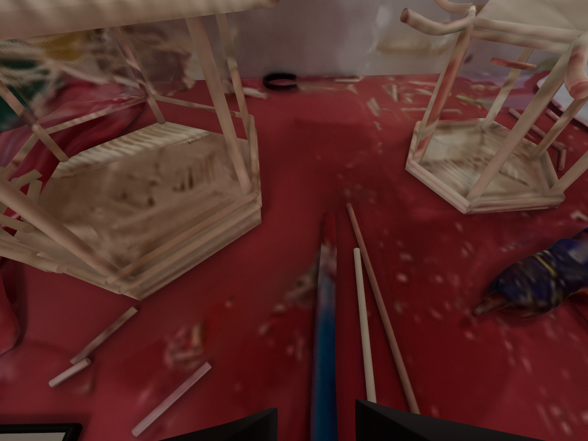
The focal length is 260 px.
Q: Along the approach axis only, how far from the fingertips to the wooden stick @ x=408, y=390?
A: The gripper's remaining advance to be level with the wooden stick @ x=408, y=390 is 0.046 metres.
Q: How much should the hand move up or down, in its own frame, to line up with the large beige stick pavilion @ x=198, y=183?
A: In the gripper's frame, the large beige stick pavilion @ x=198, y=183 sits relative to its pointing line, up or down, at 0.130 metres up.
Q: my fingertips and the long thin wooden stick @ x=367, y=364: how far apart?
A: The gap from the gripper tips to the long thin wooden stick @ x=367, y=364 is around 0.059 metres.
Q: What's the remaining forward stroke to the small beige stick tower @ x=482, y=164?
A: Ignoring sideways offset, the small beige stick tower @ x=482, y=164 is ahead of the fingertips along the approach axis by 0.144 metres.
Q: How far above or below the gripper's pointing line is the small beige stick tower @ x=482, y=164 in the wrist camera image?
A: Looking through the wrist camera, the vertical separation between the gripper's forward line and the small beige stick tower @ x=482, y=164 is 0.156 metres up.
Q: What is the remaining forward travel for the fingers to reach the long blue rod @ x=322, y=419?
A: The forward distance from the fingertips along the tool axis to the long blue rod @ x=322, y=419 is 0.036 metres.
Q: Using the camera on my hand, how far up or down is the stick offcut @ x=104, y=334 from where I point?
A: To bring the jaws onto the stick offcut @ x=104, y=334 vertically in the wrist view, the gripper should travel 0.016 metres up.
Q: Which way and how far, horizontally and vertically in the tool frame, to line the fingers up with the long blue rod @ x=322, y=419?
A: In the gripper's own frame, pointing the fingers straight at the long blue rod @ x=322, y=419 calls for a shift of 0.002 metres to the right and 0.019 metres down.
